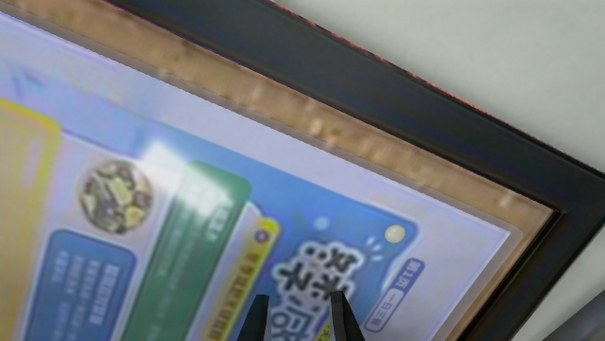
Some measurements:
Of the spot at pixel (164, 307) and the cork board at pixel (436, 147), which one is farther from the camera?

spot at pixel (164, 307)

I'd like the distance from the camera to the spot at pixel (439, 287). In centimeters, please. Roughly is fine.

19

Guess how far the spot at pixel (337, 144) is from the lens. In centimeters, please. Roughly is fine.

16

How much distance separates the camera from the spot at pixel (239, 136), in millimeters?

150

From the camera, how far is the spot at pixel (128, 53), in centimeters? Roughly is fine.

14

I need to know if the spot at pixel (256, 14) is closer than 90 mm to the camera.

no

